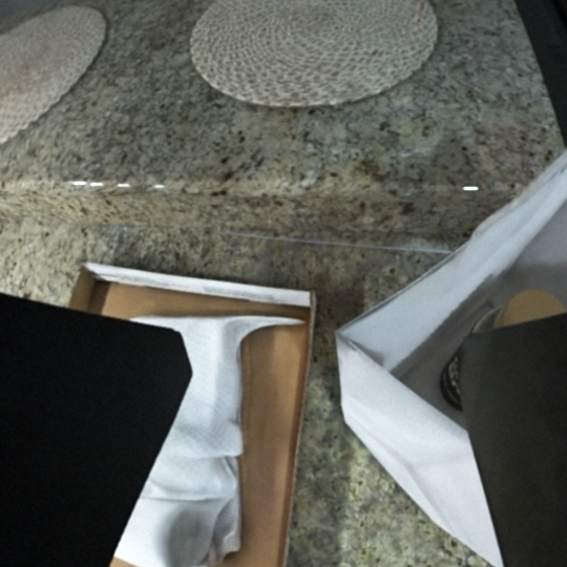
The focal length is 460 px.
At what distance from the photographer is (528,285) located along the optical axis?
1.334 ft

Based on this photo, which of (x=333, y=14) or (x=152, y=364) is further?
(x=333, y=14)

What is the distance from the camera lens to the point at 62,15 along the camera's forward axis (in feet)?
2.441

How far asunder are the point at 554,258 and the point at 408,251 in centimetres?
23.3

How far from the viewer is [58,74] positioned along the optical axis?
651 mm

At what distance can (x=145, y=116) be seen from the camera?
1.880ft

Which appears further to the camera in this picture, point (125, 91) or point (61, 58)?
point (61, 58)

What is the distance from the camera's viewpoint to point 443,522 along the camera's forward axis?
1.090 feet

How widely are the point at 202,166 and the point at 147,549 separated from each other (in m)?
0.422

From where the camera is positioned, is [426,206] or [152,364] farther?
[426,206]

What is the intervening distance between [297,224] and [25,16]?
0.821 meters

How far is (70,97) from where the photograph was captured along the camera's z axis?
2.047 ft

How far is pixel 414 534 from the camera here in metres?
0.432

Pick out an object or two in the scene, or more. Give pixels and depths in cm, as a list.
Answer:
- round placemat (360, 14): 59.2 cm

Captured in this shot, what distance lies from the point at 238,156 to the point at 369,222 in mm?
181

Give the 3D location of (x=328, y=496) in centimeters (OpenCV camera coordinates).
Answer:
(4.0, 23.6, 46.6)

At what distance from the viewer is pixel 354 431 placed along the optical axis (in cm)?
48.2

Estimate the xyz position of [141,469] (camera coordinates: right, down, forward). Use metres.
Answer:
(-0.024, 0.031, 0.070)
